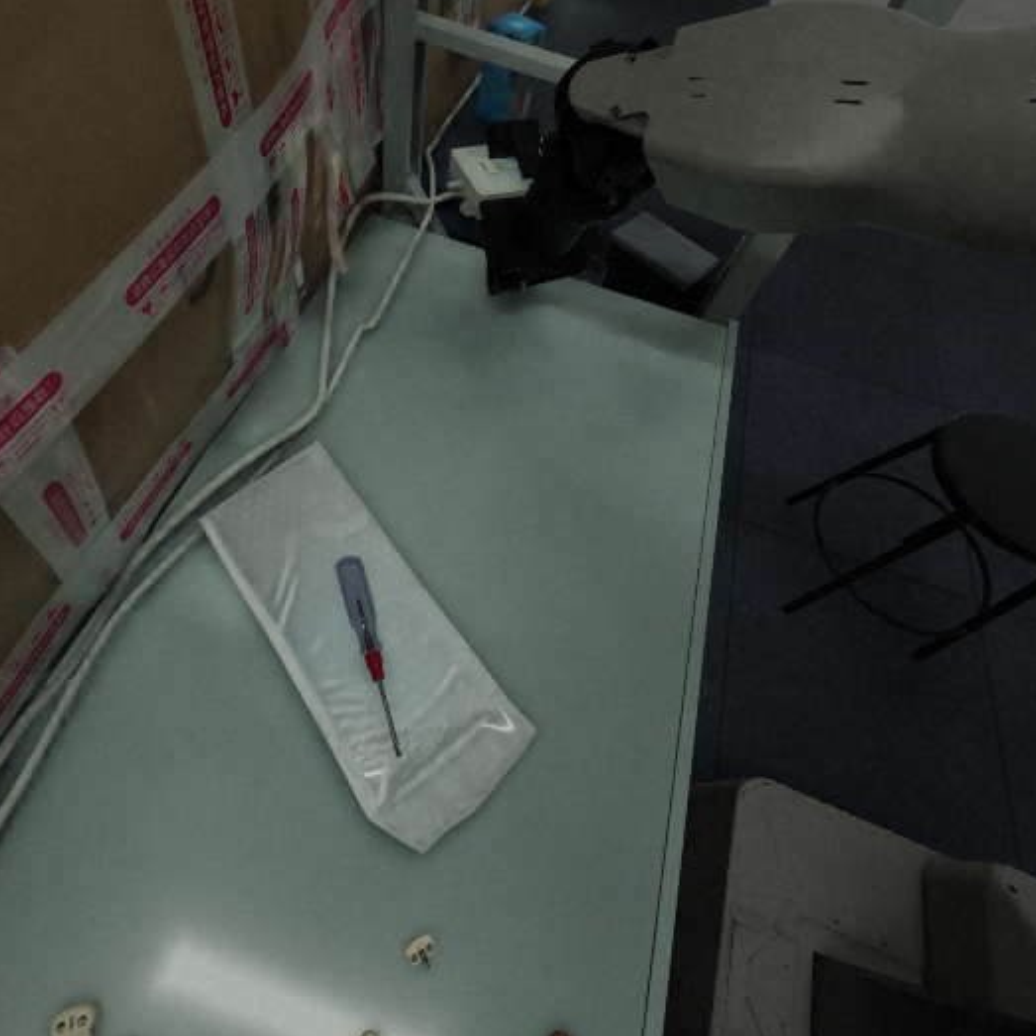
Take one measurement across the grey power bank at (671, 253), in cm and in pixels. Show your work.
Real size: about 10.6 cm
Opposite edges: (626, 223), (702, 275)
Size in the image = sqrt((702 - 626)^2 + (275 - 223)^2) = 92 px
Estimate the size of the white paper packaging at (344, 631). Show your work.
Real size: about 27.0 cm
Opposite edges: (238, 491), (477, 807)
Size in the image = sqrt((477 - 238)^2 + (807 - 491)^2) = 396 px
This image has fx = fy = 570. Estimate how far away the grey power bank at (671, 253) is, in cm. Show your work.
Distance = focal length * real size / size in the image = 570 * 10.6 / 92 = 65.7 cm
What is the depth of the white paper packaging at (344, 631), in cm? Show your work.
Distance = focal length * real size / size in the image = 570 * 27.0 / 396 = 38.9 cm
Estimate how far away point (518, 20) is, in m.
0.68
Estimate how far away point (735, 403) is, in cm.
161.0
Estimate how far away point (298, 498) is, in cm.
43.1
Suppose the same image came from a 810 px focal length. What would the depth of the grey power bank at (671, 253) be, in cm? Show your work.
Distance = focal length * real size / size in the image = 810 * 10.6 / 92 = 93.3 cm
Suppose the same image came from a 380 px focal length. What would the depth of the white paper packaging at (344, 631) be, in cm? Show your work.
Distance = focal length * real size / size in the image = 380 * 27.0 / 396 = 25.9 cm
